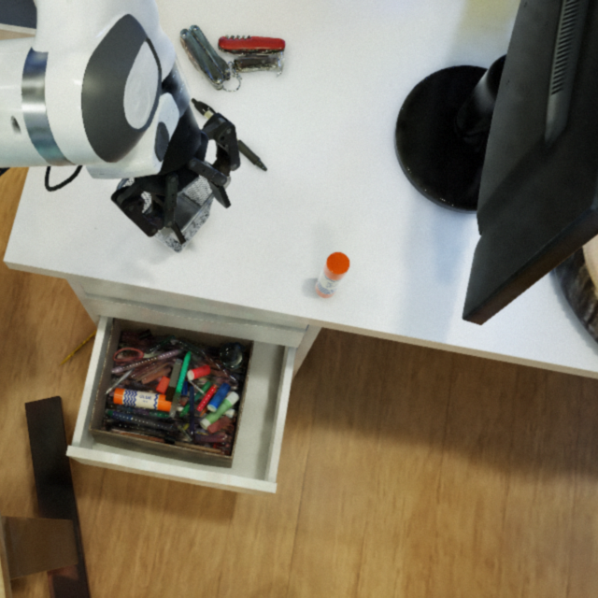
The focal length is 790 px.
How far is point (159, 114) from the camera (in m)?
0.654
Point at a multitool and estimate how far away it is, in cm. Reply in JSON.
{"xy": [199, 42], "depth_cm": 107.8}
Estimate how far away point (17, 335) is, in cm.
173.9
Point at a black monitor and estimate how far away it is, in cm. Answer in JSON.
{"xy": [519, 170], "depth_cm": 71.7}
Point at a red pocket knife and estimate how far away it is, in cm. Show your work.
Position in the image: (236, 46)
Edge pixels: (217, 44), (284, 48)
Apparent size = √((284 − 217)² + (48 − 44)²) = 67 px
Actual size ≈ 9.1 cm
Depth = focal length × actual size / apparent size = 790 × 9.1 / 67 = 107.3 cm
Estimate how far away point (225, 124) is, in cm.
77.5
